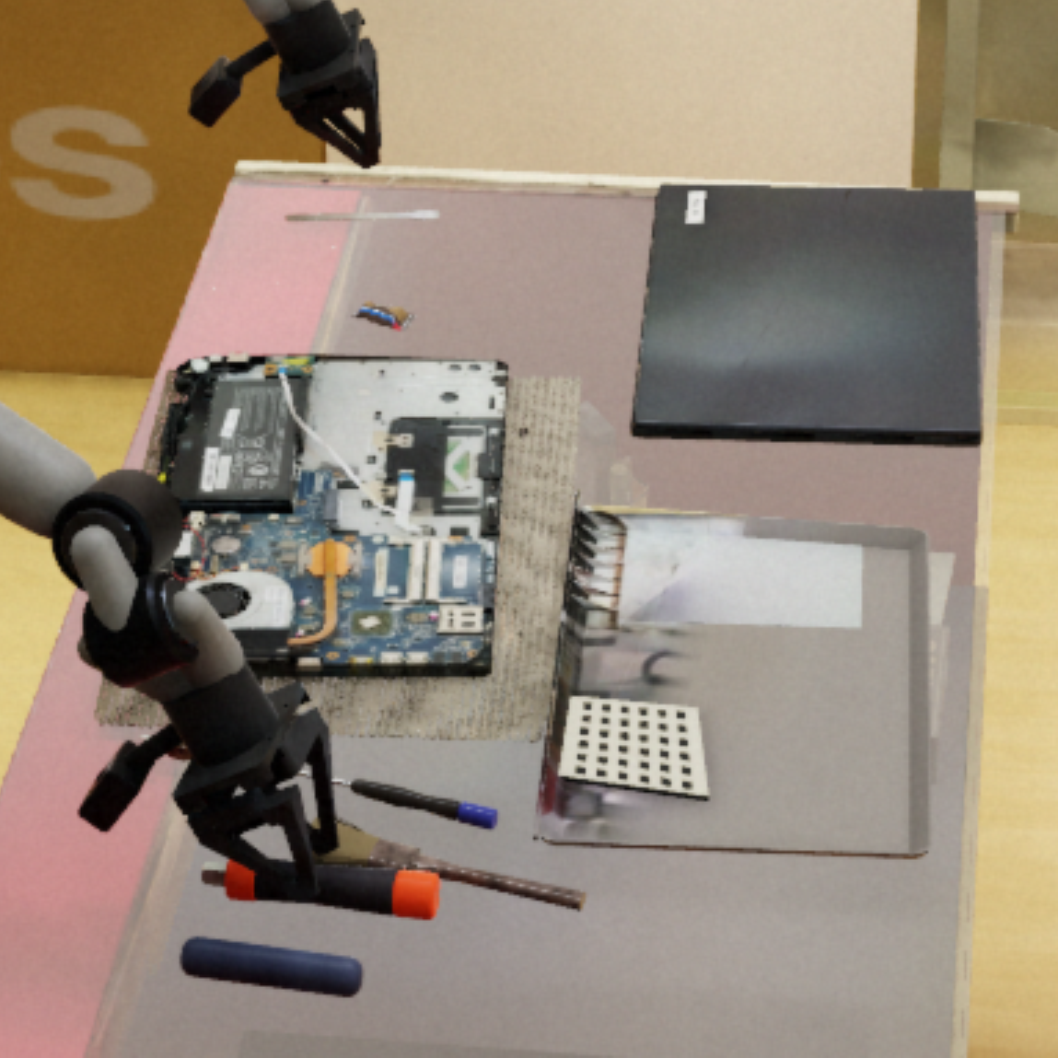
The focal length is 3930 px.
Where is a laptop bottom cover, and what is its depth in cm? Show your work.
Location: (777, 686)
Edge pixels: (555, 666), (930, 708)
Apparent span = √((930 − 555)² + (708 − 666)²) = 377 px
True span ≈ 24.5 cm
Depth = focal length × true span ÷ apparent span = 3930 × 24.5 ÷ 377 = 255.4 cm
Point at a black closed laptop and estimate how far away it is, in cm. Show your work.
Location: (832, 310)
Edge pixels: (643, 311), (980, 318)
Apparent span = √((980 − 643)² + (318 − 311)²) = 337 px
True span ≈ 24.7 cm
Depth = focal length × true span ÷ apparent span = 3930 × 24.7 ÷ 337 = 288.0 cm
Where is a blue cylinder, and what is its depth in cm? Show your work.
Location: (269, 970)
Edge pixels: (180, 954), (361, 978)
Apparent span = √((361 − 180)² + (978 − 954)²) = 183 px
True span ≈ 11.0 cm
Depth = focal length × true span ÷ apparent span = 3930 × 11.0 ÷ 183 = 236.2 cm
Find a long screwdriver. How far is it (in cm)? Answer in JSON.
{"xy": [490, 819], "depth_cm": 244.5}
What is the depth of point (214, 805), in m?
2.325
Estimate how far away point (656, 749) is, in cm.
250.4
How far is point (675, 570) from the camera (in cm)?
267.7
